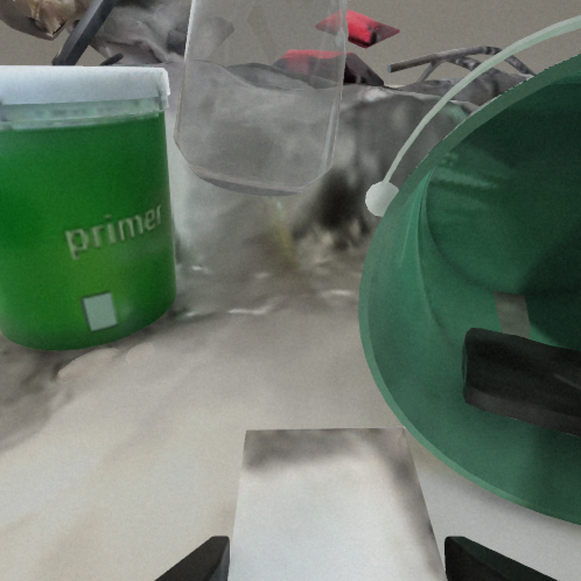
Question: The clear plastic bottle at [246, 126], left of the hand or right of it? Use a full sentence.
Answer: Aligning the TCP with the clear plastic bottle requires a shift to the left.

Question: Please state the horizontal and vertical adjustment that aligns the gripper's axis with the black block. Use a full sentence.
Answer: To aim the arm at the black block, jog it 11.7 cm to the right and 2.3 cm up.

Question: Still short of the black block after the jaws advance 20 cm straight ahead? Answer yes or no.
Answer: No.

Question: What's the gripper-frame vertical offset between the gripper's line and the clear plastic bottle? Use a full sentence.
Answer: Looking through the wrist camera, the vertical separation between the gripper's forward line and the clear plastic bottle is 18.6 cm up.

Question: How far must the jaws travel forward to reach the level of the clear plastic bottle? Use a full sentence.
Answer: The forward offset of the clear plastic bottle from the gripper's fingertips along the approach axis is 15.7 cm.

